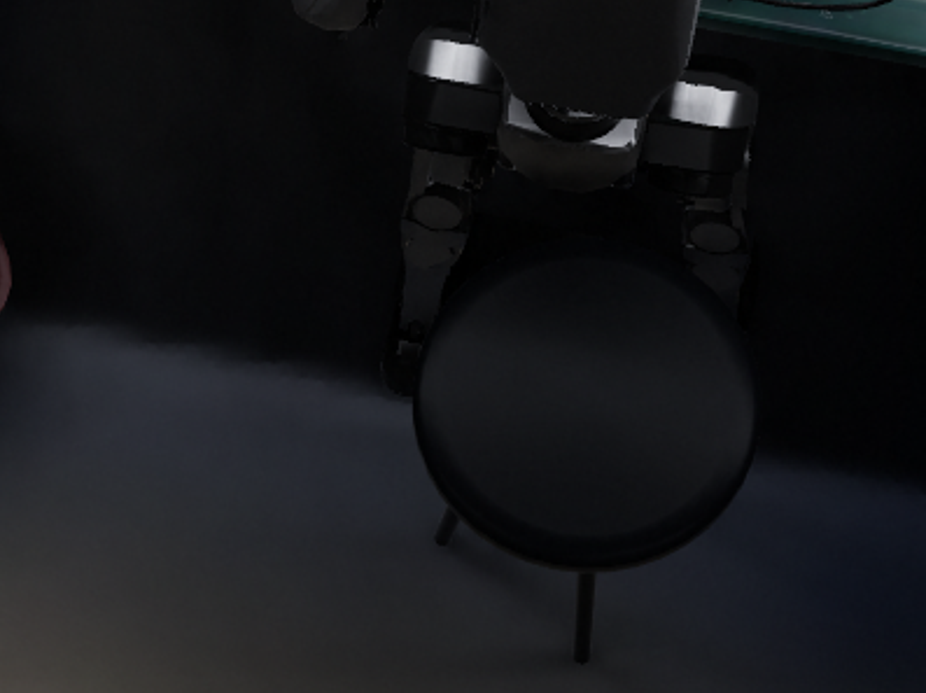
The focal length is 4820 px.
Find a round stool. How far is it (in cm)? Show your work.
Location: (600, 451)
Endpoints: (448, 299), (701, 533)
Size in the image = sqrt((701 - 448)^2 + (533 - 299)^2) = 345 px
Actual size ≈ 33.7 cm
Distance from the camera = focal length * actual size / size in the image = 4820 * 33.7 / 345 = 470.8 cm
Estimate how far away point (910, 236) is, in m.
5.17
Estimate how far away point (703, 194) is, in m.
4.49
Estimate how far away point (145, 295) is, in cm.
514.7
